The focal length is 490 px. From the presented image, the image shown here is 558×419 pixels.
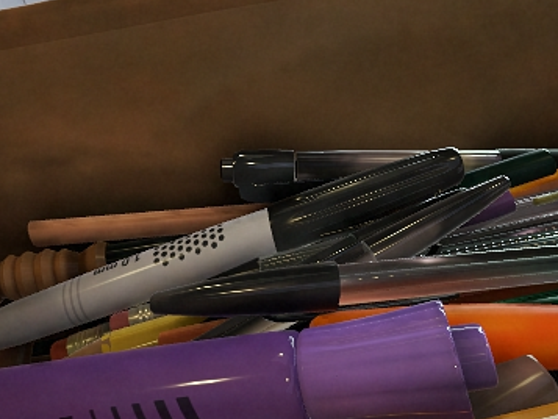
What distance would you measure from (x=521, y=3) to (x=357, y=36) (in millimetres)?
43

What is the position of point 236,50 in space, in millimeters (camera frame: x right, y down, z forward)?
(-11, -40, 123)

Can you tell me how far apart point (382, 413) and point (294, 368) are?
0.014 meters

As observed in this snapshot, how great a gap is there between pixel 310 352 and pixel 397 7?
9.0cm

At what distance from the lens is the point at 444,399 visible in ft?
0.214

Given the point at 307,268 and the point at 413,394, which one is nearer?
the point at 413,394

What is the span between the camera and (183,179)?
0.466 feet

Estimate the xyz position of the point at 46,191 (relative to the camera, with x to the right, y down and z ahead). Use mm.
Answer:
(-66, -5, 138)

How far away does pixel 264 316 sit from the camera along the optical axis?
3.40 inches

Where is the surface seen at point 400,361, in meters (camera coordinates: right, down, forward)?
(0.017, 0.021, 0.067)

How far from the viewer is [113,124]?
0.428 feet

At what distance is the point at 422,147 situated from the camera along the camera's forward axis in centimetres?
14.3

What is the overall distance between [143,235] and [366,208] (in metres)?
0.063

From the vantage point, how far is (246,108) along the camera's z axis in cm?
13.2

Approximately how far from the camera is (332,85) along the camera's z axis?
0.130 meters

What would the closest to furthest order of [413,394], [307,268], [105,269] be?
[413,394]
[307,268]
[105,269]

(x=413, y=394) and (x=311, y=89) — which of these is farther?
(x=311, y=89)

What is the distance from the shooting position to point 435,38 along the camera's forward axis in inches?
4.97

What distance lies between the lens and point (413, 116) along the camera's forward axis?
5.42 inches

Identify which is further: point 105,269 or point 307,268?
point 105,269

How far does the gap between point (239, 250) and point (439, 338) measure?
64 mm

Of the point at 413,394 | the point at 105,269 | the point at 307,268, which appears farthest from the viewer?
the point at 105,269

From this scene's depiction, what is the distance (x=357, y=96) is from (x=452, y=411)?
89mm
